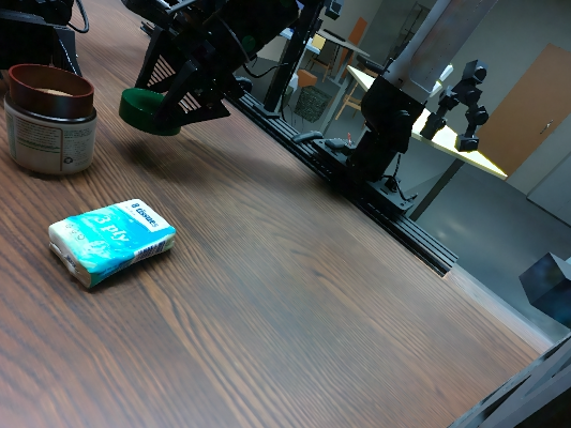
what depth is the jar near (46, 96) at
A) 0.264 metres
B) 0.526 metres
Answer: A) 0.264 metres
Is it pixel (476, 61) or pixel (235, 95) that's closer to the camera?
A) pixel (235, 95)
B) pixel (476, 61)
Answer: A) pixel (235, 95)
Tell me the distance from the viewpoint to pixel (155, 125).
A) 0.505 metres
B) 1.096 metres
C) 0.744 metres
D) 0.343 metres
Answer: D) 0.343 metres
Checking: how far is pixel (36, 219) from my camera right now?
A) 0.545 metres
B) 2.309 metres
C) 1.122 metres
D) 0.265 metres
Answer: D) 0.265 metres
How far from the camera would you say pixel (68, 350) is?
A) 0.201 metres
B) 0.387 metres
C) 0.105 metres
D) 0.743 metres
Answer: A) 0.201 metres
